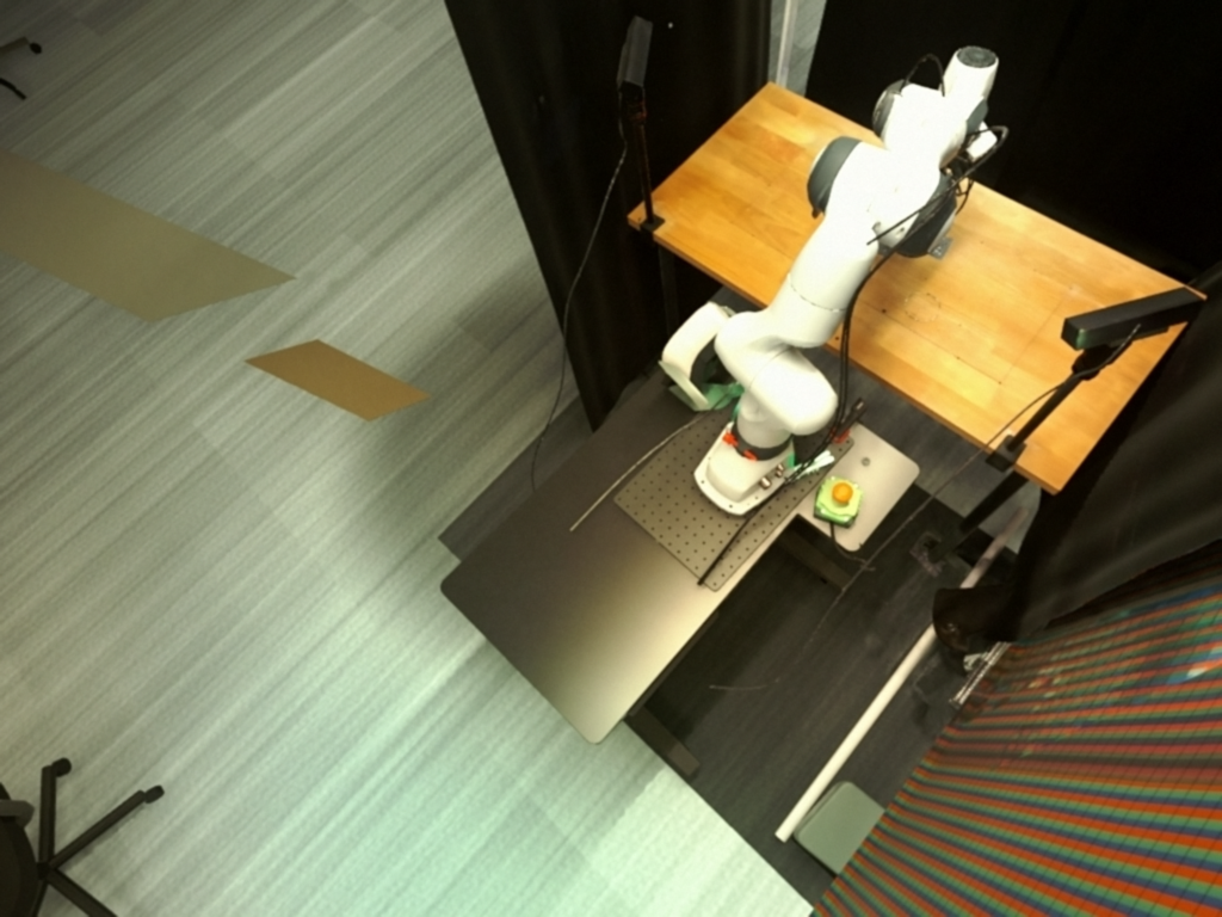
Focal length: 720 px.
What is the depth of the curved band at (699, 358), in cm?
150.0
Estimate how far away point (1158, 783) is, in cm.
97.6
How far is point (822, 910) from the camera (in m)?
1.788
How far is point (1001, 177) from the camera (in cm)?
211.1
